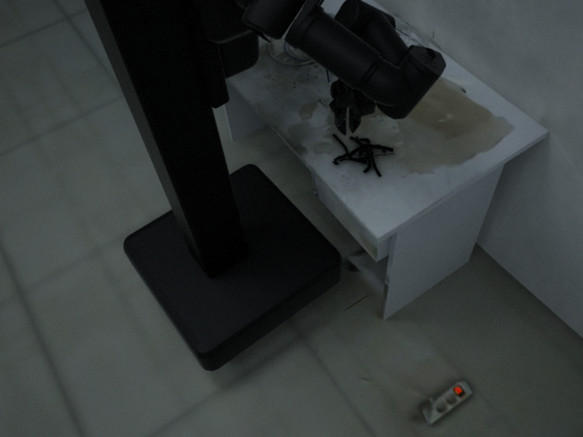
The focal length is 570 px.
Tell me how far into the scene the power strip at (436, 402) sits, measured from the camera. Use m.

1.9

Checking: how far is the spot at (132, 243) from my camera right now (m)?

2.0

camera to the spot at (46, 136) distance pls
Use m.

2.7

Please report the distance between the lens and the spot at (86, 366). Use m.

2.1

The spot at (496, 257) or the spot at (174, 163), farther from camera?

spot at (496, 257)

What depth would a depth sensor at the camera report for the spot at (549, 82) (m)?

1.5

